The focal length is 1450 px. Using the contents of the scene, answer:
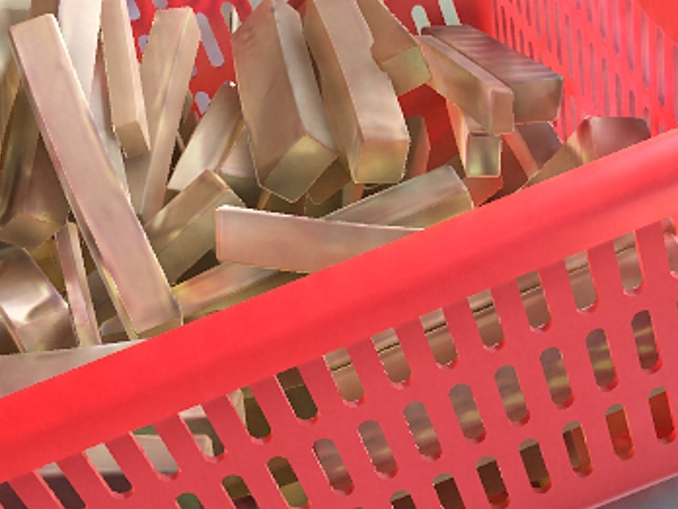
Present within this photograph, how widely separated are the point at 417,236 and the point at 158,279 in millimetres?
111

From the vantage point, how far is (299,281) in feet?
0.86

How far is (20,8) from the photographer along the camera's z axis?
0.43m

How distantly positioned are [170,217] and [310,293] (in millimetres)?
137

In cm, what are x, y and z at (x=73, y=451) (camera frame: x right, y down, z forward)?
(-4.7, 3.4, 25.5)

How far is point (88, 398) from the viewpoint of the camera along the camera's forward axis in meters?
0.26

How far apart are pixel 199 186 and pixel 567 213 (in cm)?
15.7

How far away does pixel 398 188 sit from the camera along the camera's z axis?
38.8 cm

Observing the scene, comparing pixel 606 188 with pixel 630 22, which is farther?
pixel 630 22

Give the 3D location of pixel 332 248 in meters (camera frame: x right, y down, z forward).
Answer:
(-0.002, -0.001, 0.359)

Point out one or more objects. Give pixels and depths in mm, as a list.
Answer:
- light brown rectangular block (480,88): 415 mm

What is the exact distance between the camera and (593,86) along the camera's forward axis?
15.55 inches

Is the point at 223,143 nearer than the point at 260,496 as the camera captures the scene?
No

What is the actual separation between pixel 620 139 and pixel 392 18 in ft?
0.35

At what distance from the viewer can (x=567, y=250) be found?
25.4 centimetres

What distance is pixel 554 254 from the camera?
25.4 centimetres

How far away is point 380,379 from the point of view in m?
0.29

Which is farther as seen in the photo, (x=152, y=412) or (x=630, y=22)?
(x=630, y=22)
